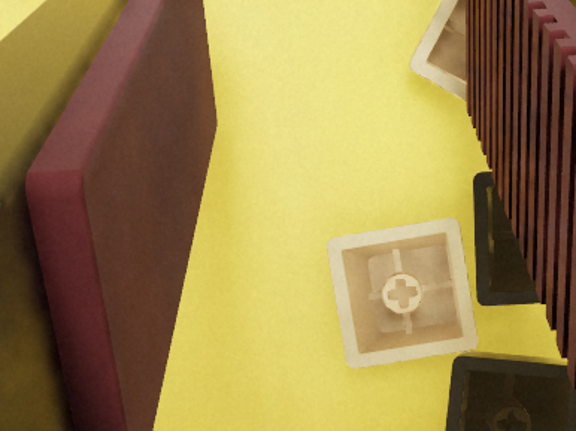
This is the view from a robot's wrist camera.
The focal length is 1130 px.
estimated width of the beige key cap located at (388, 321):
18 mm
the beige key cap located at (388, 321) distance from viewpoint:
159 mm
